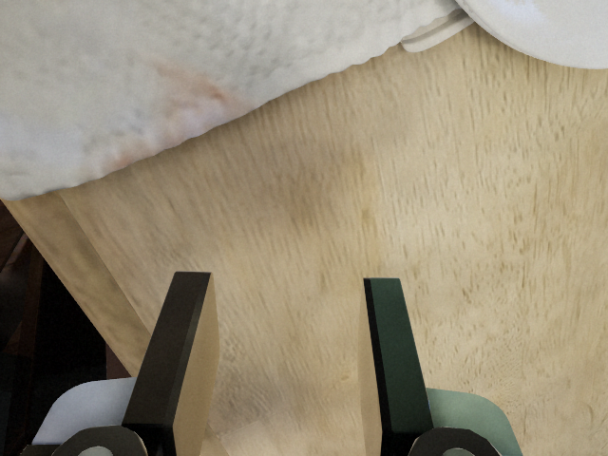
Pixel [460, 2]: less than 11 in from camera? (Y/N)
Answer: Y
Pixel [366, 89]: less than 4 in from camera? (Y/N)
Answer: N
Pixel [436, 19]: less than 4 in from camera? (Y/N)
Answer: N
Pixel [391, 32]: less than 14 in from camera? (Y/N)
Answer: Y
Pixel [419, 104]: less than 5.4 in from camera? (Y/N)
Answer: N
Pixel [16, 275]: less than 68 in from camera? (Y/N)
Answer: Y
